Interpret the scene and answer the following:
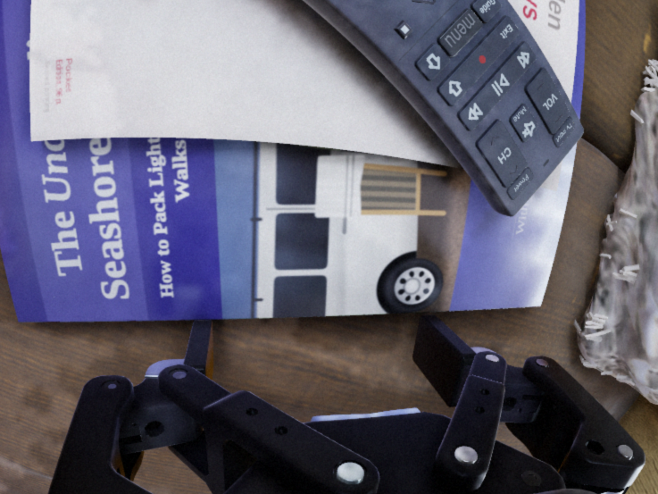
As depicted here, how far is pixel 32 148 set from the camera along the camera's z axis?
0.347ft

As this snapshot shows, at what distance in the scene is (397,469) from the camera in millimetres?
75

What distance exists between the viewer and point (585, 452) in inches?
3.01

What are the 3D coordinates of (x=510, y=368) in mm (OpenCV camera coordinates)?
(65, 40, 127)

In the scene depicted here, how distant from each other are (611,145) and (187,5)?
19.6 cm

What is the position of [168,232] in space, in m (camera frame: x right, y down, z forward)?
(-0.054, -0.005, 0.127)

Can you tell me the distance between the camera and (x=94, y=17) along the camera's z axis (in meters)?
0.09

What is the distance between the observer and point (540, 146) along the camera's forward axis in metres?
0.11

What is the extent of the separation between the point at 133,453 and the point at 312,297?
0.08m

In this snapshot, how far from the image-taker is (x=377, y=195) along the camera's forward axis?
138 millimetres

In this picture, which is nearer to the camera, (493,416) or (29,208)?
(493,416)

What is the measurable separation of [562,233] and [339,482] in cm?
16.7

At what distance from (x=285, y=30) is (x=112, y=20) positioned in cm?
5.2

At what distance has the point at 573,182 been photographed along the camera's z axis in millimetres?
168

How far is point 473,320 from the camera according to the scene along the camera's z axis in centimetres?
18.2

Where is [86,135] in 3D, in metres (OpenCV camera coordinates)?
(-0.073, -0.037, 0.104)

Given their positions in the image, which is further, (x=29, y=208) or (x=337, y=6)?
(x=29, y=208)

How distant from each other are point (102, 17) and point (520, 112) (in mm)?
126

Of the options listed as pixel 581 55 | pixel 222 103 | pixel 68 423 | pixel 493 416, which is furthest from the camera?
pixel 68 423

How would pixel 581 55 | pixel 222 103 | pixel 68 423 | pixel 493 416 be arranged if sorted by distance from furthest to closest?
pixel 68 423
pixel 581 55
pixel 222 103
pixel 493 416

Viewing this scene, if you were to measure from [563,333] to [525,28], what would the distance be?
0.565ft

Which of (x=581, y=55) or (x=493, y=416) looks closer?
(x=493, y=416)

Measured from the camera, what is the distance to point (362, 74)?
11.4 centimetres
